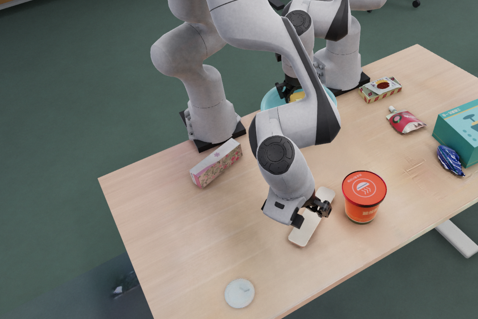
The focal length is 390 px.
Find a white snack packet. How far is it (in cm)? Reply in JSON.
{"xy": [389, 85], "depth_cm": 136.8}
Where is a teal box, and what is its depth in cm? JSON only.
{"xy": [473, 159], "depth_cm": 112.0}
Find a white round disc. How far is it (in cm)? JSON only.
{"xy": [245, 292], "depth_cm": 94.7}
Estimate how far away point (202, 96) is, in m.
1.153
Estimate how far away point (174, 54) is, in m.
1.000
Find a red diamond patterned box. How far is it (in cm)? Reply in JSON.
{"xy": [370, 98], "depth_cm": 135.3}
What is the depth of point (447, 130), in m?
1.156
